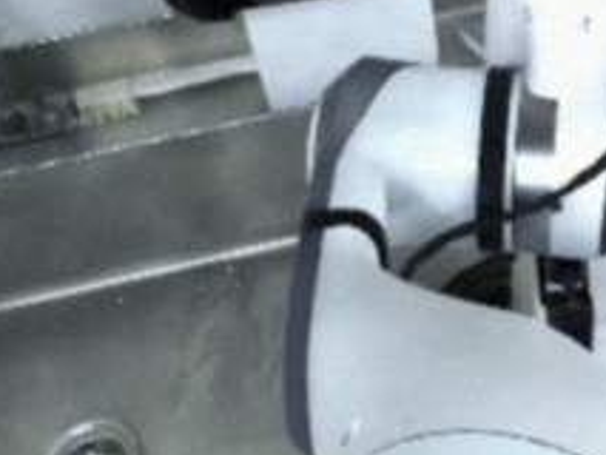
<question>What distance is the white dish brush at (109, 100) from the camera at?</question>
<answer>~1.31 metres</answer>
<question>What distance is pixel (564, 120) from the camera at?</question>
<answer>~0.49 metres</answer>
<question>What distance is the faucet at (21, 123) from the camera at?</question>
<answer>~1.31 metres</answer>
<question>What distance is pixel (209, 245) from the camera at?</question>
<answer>~1.46 metres</answer>
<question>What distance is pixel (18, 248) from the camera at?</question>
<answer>~1.41 metres</answer>
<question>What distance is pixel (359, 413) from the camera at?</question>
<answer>~0.34 metres</answer>
